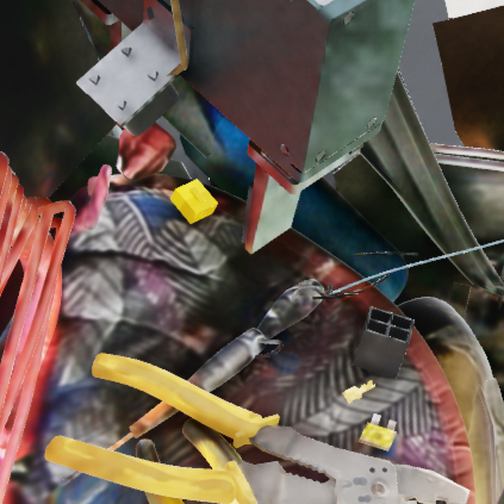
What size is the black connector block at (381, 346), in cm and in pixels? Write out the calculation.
Real span ≈ 3.7 cm
Edge pixels: (374, 371), (393, 313)
Apparent span = √((393 - 374)² + (371 - 313)²) = 61 px
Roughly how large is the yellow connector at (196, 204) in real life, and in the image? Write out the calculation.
Real span ≈ 2.5 cm
Edge pixels: (181, 186), (206, 216)
Apparent span = √((206 - 181)² + (216 - 186)²) = 39 px
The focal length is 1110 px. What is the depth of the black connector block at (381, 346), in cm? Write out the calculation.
Depth = focal length · real span / apparent span = 1110 · 3.7 / 61 = 67.3 cm
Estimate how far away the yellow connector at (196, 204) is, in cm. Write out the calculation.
Depth = focal length · real span / apparent span = 1110 · 2.5 / 39 = 71.2 cm
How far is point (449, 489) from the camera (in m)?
0.618
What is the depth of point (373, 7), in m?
0.359
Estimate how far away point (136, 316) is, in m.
0.683
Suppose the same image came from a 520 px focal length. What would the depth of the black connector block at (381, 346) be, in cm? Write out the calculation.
Depth = focal length · real span / apparent span = 520 · 3.7 / 61 = 31.5 cm
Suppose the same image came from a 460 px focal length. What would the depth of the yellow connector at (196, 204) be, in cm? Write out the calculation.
Depth = focal length · real span / apparent span = 460 · 2.5 / 39 = 29.5 cm
